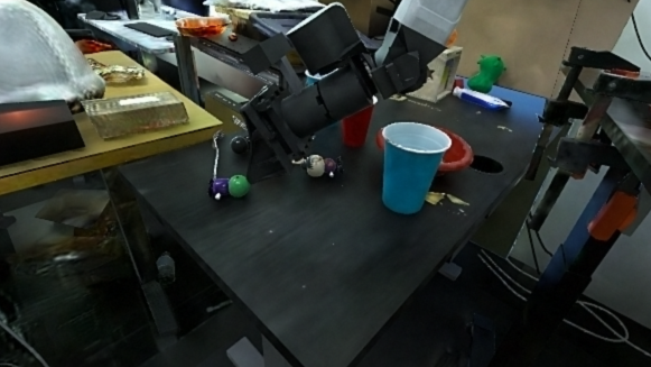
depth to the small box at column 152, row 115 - 615 mm
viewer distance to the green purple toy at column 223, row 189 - 491 mm
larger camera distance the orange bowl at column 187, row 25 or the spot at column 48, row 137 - the orange bowl at column 187, row 25
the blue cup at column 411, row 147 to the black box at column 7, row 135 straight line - 596 mm
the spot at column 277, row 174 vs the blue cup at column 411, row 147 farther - the blue cup at column 411, row 147
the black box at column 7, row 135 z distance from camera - 482 mm
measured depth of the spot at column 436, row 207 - 511 mm
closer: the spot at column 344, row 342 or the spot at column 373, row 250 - the spot at column 344, row 342
